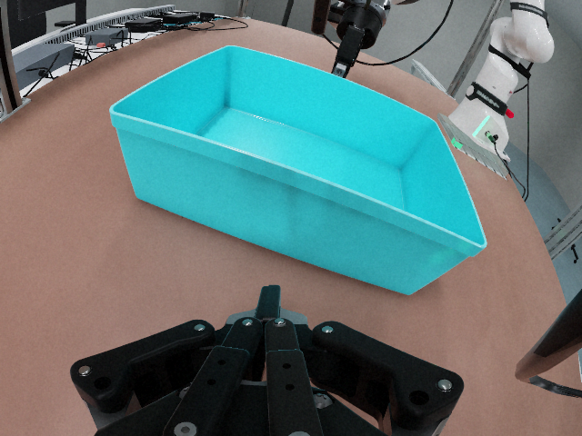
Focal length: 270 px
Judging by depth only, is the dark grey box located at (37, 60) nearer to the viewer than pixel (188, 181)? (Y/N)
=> N
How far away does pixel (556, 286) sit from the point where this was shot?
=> Pixel (556, 286) appears at a camera distance of 0.353 meters.
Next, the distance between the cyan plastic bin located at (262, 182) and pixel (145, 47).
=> The distance from the cyan plastic bin located at (262, 182) to pixel (145, 47) is 0.674 meters.
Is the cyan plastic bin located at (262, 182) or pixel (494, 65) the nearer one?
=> Of the two, the cyan plastic bin located at (262, 182) and pixel (494, 65), the one nearest the camera is the cyan plastic bin located at (262, 182).
